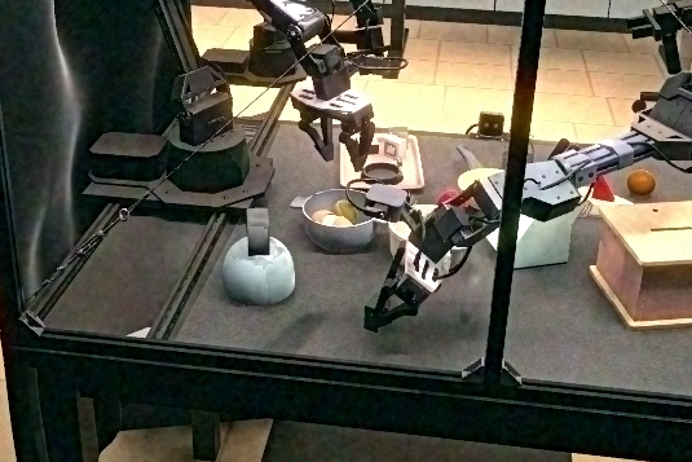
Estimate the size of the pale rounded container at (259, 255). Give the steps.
Actual size ≈ 13.3 cm
Edges: (258, 208), (258, 306)
Size in pixels = 306 - 208 = 98 px
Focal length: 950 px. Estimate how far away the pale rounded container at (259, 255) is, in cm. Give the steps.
Distance from the camera = focal length * actual size / size in pixels = 950 * 13.3 / 98 = 128.9 cm
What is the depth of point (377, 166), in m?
1.66
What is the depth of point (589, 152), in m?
1.20
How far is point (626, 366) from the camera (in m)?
1.19
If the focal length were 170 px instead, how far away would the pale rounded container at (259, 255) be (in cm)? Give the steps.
Distance from the camera = focal length * actual size / size in pixels = 170 * 13.3 / 98 = 23.1 cm
